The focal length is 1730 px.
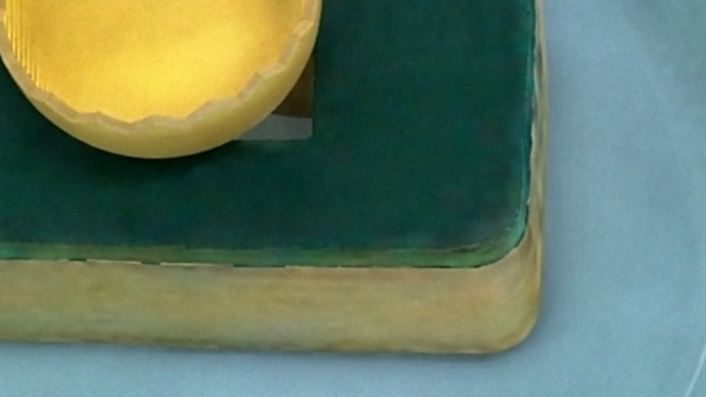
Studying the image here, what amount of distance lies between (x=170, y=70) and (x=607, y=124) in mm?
74

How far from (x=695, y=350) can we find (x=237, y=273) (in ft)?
0.23

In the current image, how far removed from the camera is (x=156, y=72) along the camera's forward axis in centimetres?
26.2

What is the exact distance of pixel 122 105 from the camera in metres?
0.26

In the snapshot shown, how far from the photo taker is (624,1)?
30.1 cm

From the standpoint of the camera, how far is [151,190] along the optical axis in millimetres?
251

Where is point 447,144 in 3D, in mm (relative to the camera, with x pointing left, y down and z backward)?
(-14, -8, -249)

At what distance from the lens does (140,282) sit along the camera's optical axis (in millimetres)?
254

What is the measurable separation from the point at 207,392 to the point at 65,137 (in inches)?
1.77

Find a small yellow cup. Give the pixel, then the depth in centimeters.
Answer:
[153,26], 26.7 centimeters

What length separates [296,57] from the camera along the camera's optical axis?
24.2cm

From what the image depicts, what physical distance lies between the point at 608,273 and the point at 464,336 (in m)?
0.03

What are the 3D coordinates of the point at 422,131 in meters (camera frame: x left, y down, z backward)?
(-0.010, -0.010, -0.251)

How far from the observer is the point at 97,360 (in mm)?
271

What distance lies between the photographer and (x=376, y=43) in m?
0.26
